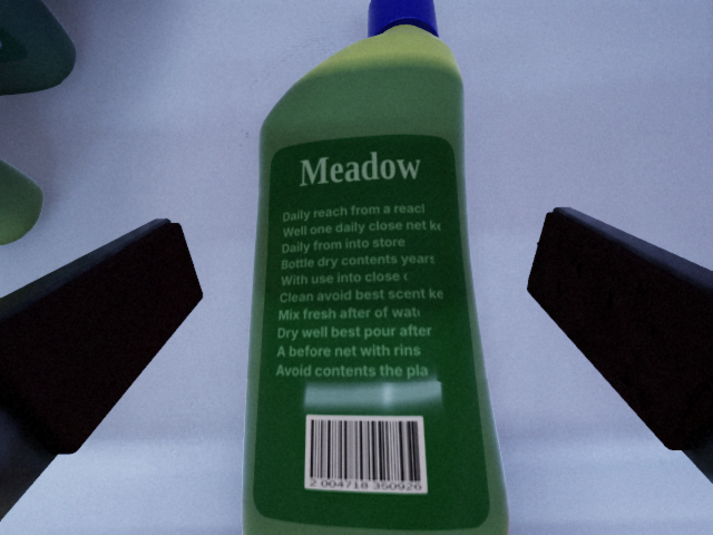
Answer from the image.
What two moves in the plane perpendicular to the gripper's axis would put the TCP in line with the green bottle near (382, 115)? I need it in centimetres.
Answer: 0.7 centimetres right; 3.0 centimetres up
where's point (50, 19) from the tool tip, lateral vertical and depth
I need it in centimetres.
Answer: 16.2 centimetres left; 7.3 centimetres up; 13.1 centimetres forward
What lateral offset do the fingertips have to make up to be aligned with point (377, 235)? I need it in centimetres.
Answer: 0.5 centimetres right
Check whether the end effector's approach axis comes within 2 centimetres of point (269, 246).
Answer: no
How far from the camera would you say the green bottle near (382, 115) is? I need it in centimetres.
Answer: about 10.3 centimetres
